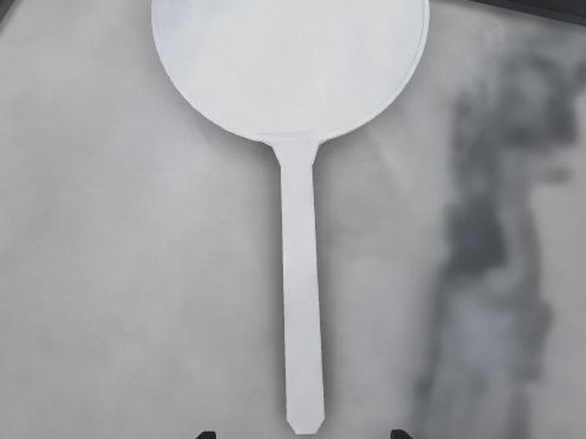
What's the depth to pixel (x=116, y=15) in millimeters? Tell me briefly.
Looks like 210 millimetres.
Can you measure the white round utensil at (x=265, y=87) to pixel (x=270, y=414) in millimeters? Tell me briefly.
Best guess: 141 millimetres.
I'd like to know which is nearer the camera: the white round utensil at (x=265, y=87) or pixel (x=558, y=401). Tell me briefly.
Pixel (x=558, y=401) is nearer.
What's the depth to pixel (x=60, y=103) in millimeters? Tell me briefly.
196 millimetres or so.
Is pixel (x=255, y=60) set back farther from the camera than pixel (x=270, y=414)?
yes
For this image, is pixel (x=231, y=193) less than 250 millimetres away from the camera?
yes
